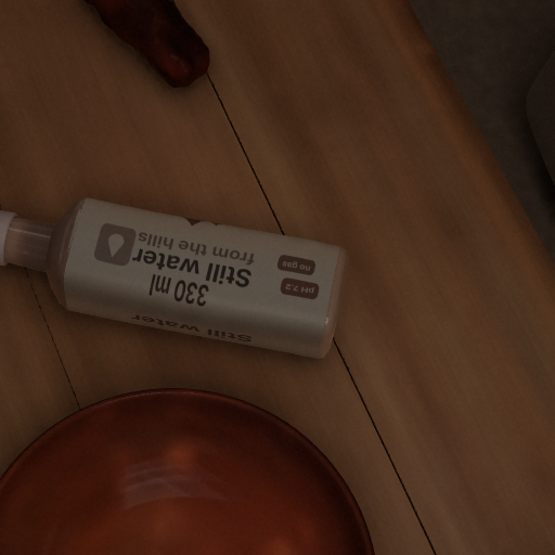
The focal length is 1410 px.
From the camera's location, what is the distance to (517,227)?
874 mm

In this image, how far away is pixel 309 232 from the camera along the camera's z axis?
2.826ft

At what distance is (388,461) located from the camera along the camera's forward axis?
0.80m

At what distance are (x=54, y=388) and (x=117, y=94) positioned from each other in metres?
0.20

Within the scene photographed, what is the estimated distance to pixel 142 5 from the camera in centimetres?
89.0

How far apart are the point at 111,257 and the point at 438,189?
22.1cm

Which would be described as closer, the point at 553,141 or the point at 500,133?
the point at 553,141

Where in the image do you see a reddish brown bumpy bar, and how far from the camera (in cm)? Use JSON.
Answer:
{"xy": [173, 50], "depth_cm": 87.9}

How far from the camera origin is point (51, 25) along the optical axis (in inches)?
36.11

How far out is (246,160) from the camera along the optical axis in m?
0.88

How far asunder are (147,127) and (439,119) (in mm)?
187

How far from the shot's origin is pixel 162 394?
74.8 cm

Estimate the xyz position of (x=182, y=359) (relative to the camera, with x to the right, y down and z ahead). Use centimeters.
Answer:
(-5.5, 4.7, 81.7)

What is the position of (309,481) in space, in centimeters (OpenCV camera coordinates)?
(1.7, 10.9, 75.1)

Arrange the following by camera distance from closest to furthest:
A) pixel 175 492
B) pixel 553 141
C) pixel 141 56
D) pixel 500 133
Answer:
1. pixel 175 492
2. pixel 141 56
3. pixel 553 141
4. pixel 500 133

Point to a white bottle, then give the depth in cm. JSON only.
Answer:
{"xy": [133, 279], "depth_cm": 78.0}

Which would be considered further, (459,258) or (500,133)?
(500,133)

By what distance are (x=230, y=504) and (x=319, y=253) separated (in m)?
0.15

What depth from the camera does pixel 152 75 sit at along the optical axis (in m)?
0.91
